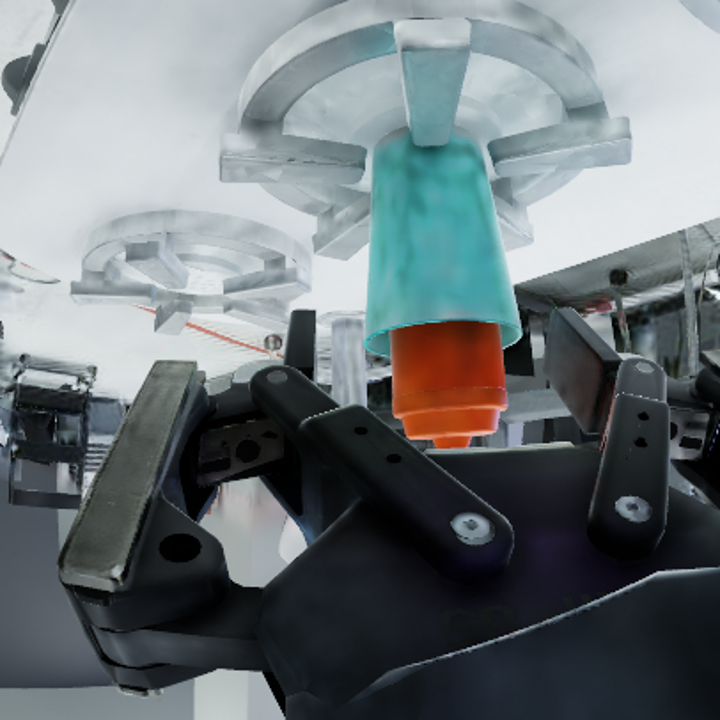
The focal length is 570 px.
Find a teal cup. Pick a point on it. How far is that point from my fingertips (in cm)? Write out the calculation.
Where the fingertips would meet: at (429, 327), depth ≈ 17.2 cm
Teal cup: at (453, 204), depth ≈ 16.3 cm
Ahead = object depth − fingertip depth = 16.3 − 17.2 = -0.9 cm
Right of the fingertips ≈ 0.6 cm
Down from the fingertips ≈ -3.6 cm
Distance = √(ahead² + right² + down²) = √((-0.9)² + 0.6² + (-3.6)²) = 3.8 cm
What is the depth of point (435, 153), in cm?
17.0
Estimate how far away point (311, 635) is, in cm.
6.2
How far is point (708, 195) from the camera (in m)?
0.241
